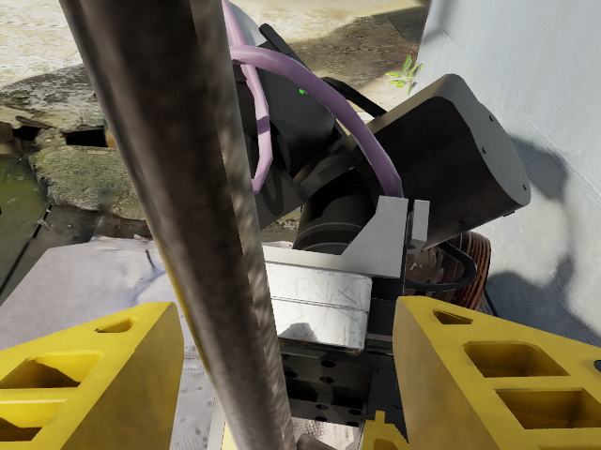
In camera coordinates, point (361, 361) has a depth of 0.210 metres.
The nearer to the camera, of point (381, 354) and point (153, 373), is point (153, 373).
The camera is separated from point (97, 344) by 0.078 metres.
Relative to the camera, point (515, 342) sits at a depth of 0.076 metres.
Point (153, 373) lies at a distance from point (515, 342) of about 0.057 metres.
